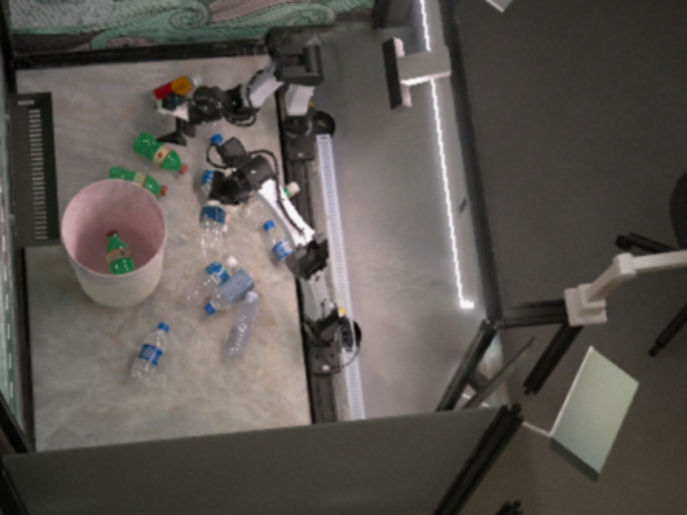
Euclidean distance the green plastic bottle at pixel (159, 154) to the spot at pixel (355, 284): 0.63 m
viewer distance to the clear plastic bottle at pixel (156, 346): 4.28 m
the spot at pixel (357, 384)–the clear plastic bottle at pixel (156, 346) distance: 0.53 m
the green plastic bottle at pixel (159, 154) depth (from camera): 4.46 m
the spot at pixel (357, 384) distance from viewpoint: 4.34 m
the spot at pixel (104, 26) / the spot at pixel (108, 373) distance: 0.97 m
